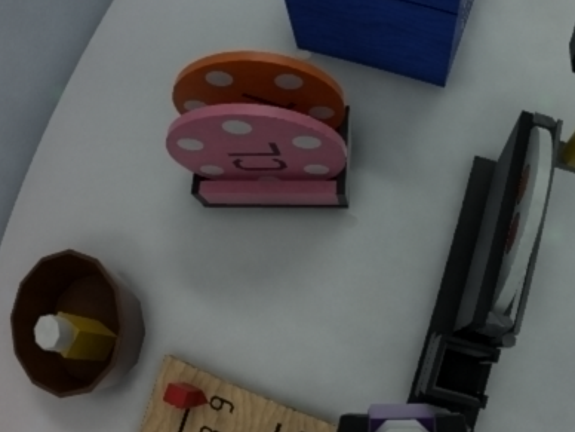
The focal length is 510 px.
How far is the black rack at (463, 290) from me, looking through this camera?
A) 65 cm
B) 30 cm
B)
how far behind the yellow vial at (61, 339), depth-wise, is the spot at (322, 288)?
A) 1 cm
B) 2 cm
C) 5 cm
C)
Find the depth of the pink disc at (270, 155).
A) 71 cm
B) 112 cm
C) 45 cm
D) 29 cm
D)
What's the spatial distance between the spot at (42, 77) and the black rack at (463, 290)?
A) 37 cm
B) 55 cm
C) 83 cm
A)
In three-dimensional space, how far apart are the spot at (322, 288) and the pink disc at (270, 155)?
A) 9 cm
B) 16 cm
A)
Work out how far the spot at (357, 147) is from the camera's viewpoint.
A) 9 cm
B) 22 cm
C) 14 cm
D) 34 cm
D)
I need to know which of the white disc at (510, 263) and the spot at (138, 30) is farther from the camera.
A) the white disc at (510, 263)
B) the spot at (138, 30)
B)
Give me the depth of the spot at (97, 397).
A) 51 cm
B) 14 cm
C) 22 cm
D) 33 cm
D)
